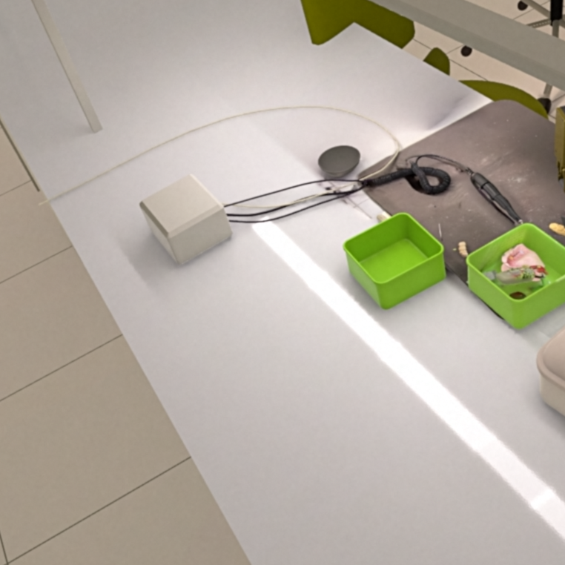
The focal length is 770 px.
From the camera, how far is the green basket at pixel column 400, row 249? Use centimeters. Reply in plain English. It's about 142 centimetres away.
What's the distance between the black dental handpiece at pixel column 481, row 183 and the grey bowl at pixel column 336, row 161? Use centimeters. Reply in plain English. 32 centimetres
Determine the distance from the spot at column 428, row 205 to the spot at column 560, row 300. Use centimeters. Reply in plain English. Straight line: 34 centimetres.
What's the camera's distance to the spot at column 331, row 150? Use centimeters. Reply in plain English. About 164 centimetres.
